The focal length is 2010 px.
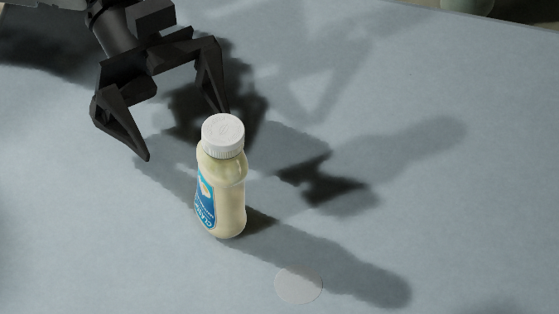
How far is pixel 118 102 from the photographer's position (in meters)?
1.938

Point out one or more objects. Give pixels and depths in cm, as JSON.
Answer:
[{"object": "bottle", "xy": [218, 219], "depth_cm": 193.4}]

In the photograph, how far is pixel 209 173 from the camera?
1.888 m

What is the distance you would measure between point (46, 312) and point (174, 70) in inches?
12.83

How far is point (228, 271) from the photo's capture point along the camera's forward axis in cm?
193.6

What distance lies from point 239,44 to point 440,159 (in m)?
0.253

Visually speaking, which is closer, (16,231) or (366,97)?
(16,231)

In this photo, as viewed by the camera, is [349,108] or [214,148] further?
[349,108]

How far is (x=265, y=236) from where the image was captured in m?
1.964

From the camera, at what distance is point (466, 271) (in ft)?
6.393

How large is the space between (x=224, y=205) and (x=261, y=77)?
22.0 cm

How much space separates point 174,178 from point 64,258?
0.471 feet

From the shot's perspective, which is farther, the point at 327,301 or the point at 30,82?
the point at 30,82

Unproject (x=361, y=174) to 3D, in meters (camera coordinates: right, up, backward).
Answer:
(0.082, -0.018, -2.017)

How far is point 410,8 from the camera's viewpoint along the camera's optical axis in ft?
7.089

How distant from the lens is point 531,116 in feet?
6.806

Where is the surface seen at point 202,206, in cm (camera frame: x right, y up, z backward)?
(-7.4, -4.8, -194.5)

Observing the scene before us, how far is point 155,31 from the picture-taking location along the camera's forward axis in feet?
6.291
